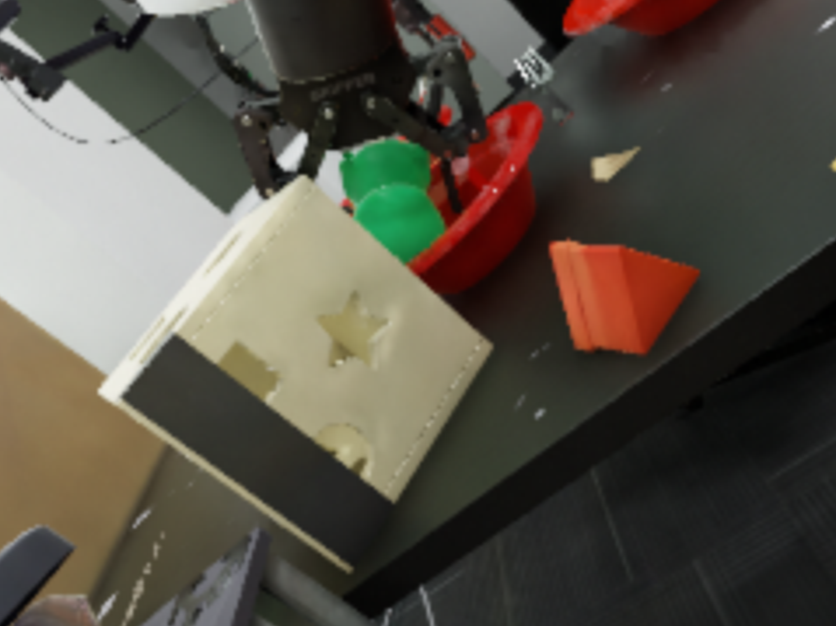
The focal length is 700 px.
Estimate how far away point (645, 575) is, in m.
1.122
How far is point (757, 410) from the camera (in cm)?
116.6
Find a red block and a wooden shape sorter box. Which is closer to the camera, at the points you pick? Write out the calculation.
Red block: pixel (599, 309), depth ≈ 29.4 cm
Wooden shape sorter box: pixel (292, 389), depth ≈ 33.6 cm
Depths: 29.4 < 33.6
Closer to the camera: red block
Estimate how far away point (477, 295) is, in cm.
45.0
